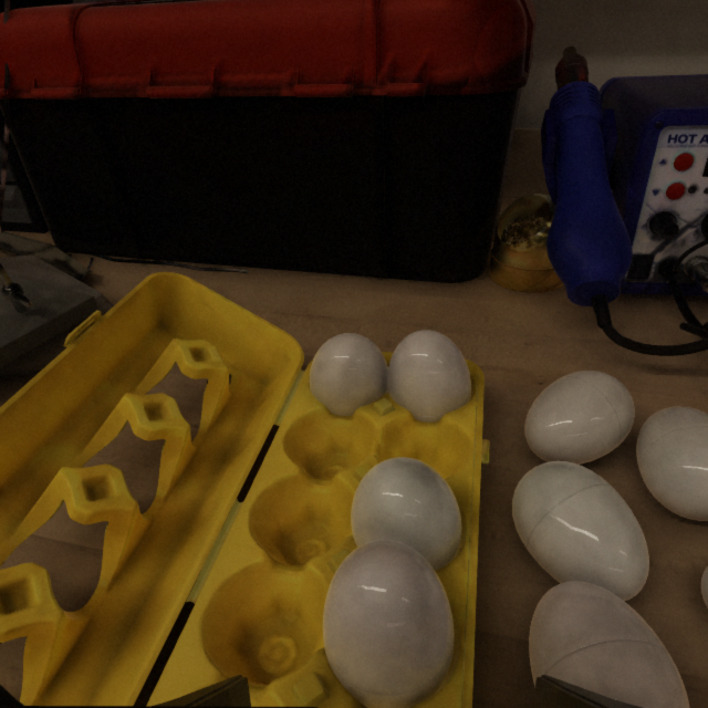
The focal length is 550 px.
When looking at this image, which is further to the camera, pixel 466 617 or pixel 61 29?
pixel 61 29

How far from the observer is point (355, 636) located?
6.67 inches

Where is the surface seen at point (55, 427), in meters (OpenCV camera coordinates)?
(-0.142, 0.035, 0.263)

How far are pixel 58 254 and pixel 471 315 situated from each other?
39.8 centimetres

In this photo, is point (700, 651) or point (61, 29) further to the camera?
point (61, 29)

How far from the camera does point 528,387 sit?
1.150ft

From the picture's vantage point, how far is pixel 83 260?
0.556m

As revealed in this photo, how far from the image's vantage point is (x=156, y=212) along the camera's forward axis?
510mm

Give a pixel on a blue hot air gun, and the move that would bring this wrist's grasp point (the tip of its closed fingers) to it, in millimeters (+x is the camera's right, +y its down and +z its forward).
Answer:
(585, 243), offset (137, -157, 207)

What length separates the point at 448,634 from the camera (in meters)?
0.179

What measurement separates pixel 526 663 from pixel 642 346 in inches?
7.93

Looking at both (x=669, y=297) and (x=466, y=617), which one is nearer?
(x=466, y=617)

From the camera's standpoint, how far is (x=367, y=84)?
394mm

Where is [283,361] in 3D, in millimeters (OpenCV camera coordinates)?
(-44, 4, 343)

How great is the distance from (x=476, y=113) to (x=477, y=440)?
24.8cm

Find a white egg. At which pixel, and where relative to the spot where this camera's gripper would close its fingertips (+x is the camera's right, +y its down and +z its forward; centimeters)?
[381, 636], offset (-0.1, -0.1, 2.5)

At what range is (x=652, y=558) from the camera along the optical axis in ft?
0.806

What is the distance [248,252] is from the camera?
1.664ft

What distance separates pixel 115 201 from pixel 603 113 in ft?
1.390
